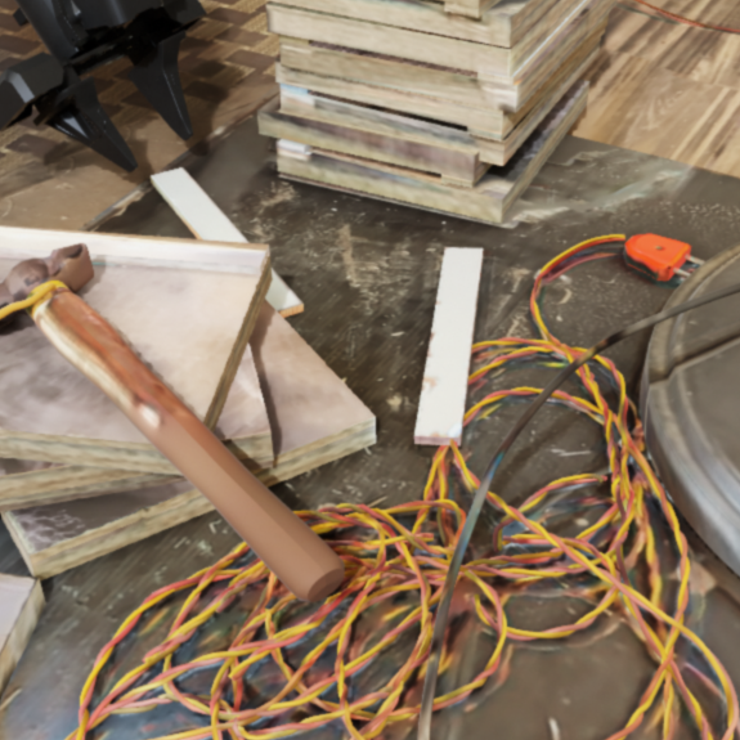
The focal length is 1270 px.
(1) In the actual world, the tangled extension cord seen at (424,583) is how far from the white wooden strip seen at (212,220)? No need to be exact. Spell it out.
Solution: Forty centimetres.
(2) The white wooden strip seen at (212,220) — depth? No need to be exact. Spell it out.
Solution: Ninety-five centimetres.
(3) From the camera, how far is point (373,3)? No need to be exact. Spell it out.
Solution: Eighty-eight centimetres.
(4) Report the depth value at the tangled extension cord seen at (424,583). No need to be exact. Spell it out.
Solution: Sixty-five centimetres.
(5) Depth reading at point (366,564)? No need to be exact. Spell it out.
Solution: Sixty-six centimetres.
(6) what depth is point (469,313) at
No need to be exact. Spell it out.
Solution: Eighty-four centimetres.
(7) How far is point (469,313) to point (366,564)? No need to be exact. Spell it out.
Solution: Twenty-four centimetres.
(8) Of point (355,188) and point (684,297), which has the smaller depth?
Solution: Point (684,297).
